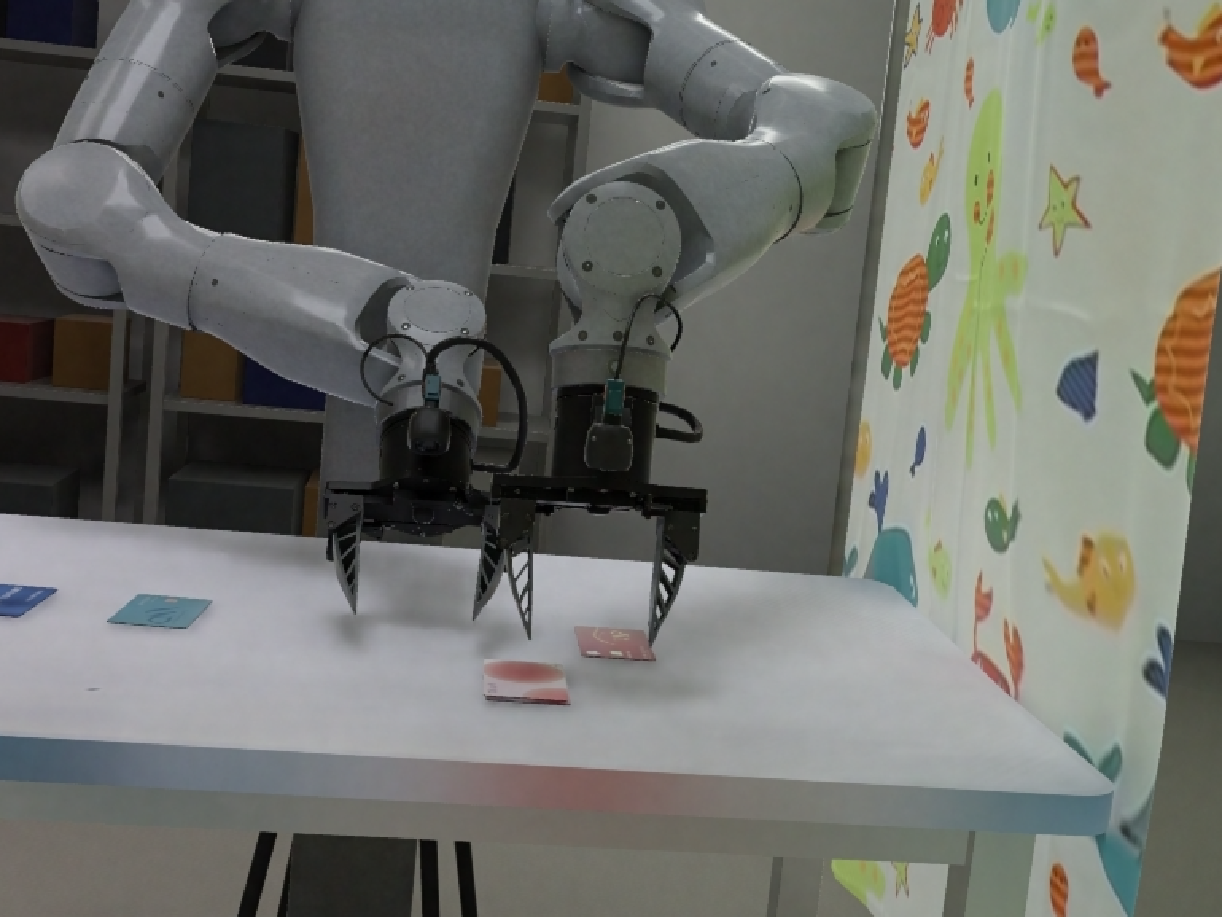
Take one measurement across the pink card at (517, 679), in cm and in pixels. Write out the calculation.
Actual span: about 5.4 cm
Endpoints: (483, 677), (566, 683)
Apparent span = sqrt((566 - 483)^2 + (683 - 677)^2) = 83 px
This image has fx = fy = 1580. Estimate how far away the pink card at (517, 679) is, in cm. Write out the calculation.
Depth = focal length * actual span / apparent span = 1580 * 5.4 / 83 = 102.8 cm
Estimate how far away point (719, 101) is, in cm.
134.6
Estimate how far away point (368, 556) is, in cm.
138.4
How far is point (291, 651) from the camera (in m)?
1.060
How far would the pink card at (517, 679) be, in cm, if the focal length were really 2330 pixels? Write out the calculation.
Depth = focal length * actual span / apparent span = 2330 * 5.4 / 83 = 151.6 cm
